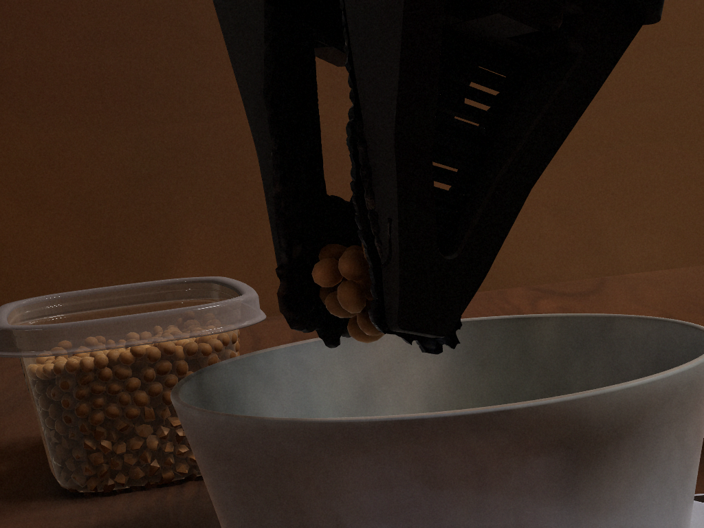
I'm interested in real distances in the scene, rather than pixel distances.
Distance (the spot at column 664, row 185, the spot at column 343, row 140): 28 centimeters
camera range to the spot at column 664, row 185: 117 centimeters
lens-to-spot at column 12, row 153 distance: 111 centimeters
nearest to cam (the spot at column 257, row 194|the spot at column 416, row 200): the spot at column 416, row 200
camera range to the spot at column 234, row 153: 112 centimeters
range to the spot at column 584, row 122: 115 centimeters
